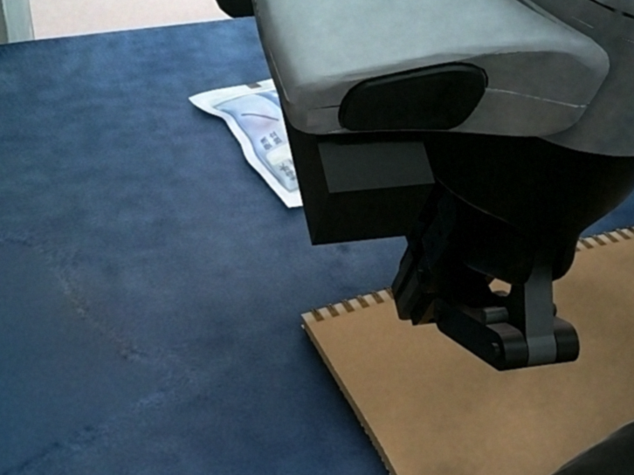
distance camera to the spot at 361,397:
47 centimeters
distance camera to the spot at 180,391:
48 centimeters
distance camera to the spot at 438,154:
28 centimeters
